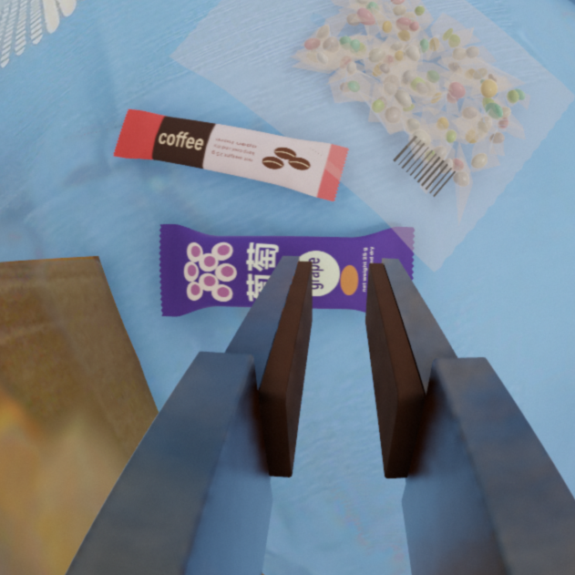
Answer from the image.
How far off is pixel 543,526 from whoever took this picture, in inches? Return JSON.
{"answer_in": 0.6}
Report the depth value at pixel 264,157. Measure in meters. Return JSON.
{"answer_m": 0.135}
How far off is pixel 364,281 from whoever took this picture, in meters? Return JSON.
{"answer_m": 0.132}
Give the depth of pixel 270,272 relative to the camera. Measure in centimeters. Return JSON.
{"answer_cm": 13.1}
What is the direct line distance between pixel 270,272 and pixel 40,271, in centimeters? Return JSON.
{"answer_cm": 8.6}
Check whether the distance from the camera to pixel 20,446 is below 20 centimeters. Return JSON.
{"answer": true}
